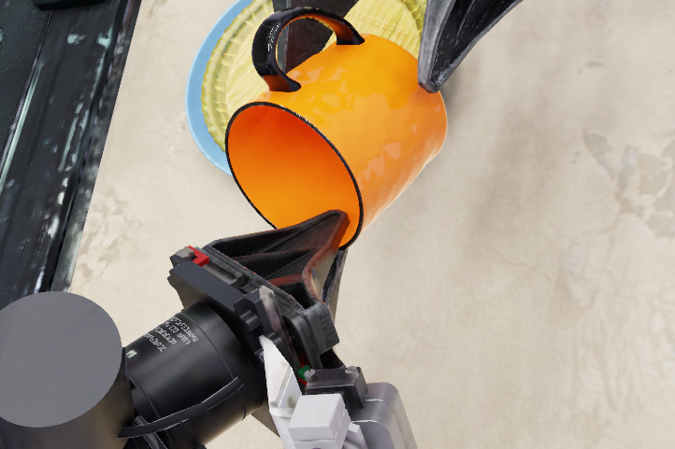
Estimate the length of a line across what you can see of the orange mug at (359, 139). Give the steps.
True span ≈ 10.1 cm
Edge pixels: (247, 102), (428, 162)
Span in pixels = √((428 − 247)² + (162 − 102)²) = 191 px
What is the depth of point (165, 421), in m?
0.499
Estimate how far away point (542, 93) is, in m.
0.813
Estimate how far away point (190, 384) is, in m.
0.533
